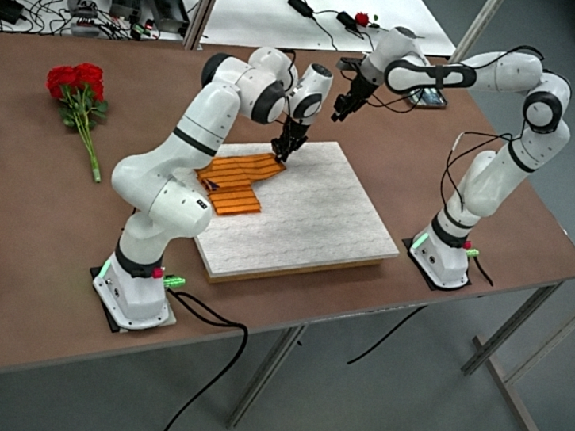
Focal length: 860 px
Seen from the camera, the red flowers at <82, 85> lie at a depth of 261 cm.
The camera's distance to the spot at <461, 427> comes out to 333 cm.
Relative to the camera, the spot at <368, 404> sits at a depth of 323 cm.
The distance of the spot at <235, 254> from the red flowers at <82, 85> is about 73 cm.
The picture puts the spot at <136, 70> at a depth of 285 cm.
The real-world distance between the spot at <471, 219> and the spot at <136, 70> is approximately 120 cm.
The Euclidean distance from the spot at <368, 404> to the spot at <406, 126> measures 106 cm.
